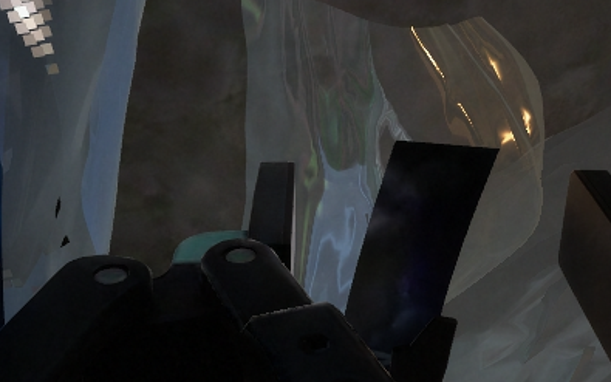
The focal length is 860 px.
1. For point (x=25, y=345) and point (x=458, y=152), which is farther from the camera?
Point (x=458, y=152).
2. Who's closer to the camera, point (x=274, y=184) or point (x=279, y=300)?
Point (x=279, y=300).
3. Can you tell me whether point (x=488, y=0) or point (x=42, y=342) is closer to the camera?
Point (x=42, y=342).
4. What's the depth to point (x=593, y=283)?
~16 cm.
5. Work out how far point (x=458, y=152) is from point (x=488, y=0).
~5 cm.
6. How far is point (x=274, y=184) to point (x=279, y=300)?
~4 cm.
